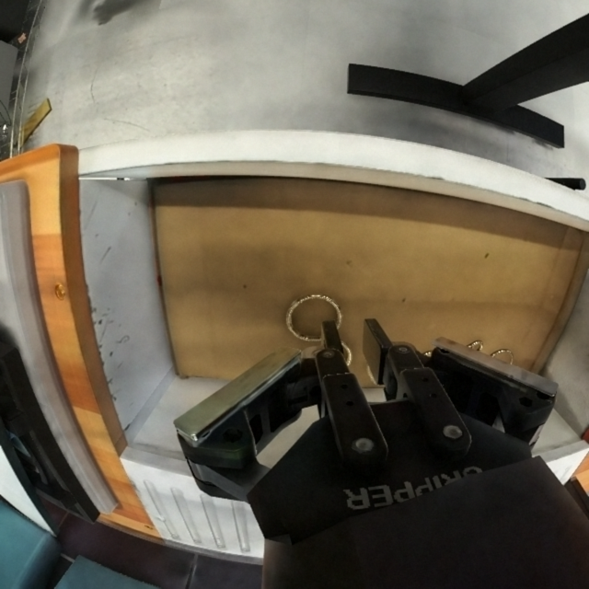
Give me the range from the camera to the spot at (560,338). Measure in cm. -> Estimated at 18.5 cm.
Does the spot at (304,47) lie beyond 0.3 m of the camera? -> yes
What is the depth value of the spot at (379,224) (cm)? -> It's roughly 16.8 cm from the lens.
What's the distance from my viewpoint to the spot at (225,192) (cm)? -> It's about 16.4 cm away.
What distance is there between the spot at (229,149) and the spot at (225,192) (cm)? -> Estimated: 7.3 cm.
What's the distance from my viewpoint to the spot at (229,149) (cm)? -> Its depth is about 9.3 cm.
